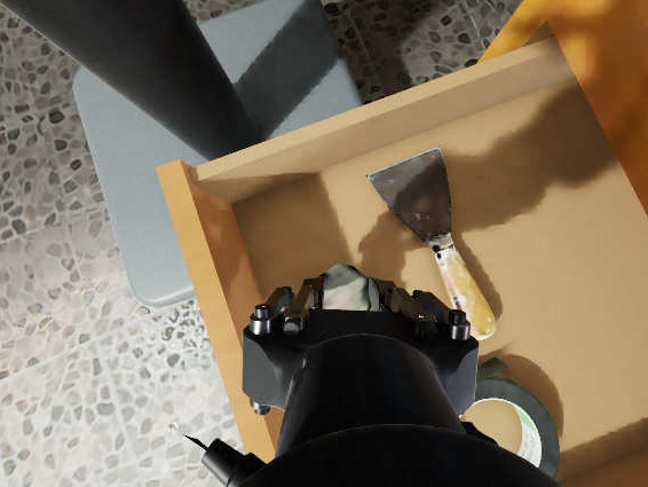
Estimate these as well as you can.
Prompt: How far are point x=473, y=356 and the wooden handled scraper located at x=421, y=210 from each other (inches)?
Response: 6.7 in

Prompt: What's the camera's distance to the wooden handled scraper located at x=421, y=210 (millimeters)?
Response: 265 mm

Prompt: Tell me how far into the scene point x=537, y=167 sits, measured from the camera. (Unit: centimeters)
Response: 26.9 cm

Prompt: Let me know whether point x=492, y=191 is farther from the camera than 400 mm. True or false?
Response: false

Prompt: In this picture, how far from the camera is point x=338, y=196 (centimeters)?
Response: 27.4 cm

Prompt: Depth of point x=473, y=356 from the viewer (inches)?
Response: 4.5 in

